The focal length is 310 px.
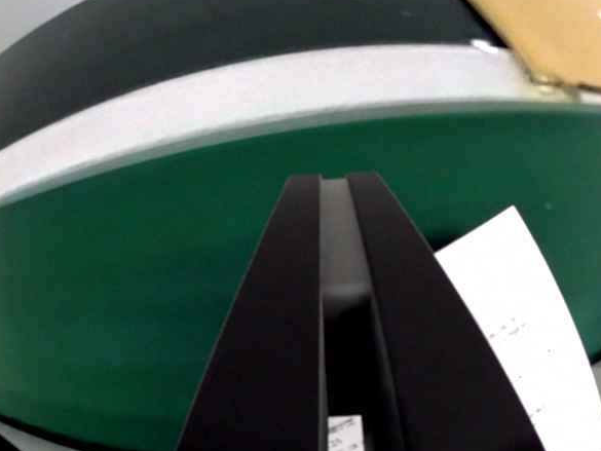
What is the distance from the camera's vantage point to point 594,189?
138 mm

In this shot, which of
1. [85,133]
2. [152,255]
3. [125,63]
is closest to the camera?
[152,255]

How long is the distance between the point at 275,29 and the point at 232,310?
23.6cm

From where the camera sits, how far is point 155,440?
0.117 m

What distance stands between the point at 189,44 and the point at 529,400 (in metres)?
0.296

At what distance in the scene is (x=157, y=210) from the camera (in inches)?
6.15

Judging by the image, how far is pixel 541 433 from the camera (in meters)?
0.068

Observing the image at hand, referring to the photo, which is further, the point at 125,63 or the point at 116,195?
the point at 125,63

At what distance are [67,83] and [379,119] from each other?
0.933 ft

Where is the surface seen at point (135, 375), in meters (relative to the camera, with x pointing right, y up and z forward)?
(-0.084, -0.076, 0.128)

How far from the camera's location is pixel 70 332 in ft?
0.449

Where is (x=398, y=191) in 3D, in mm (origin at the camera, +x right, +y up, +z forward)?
(49, 17, 148)

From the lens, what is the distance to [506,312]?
0.085m

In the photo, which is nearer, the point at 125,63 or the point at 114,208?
the point at 114,208

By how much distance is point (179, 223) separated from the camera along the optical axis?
152 mm

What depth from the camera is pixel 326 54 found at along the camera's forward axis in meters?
0.170

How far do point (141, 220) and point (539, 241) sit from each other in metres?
0.220
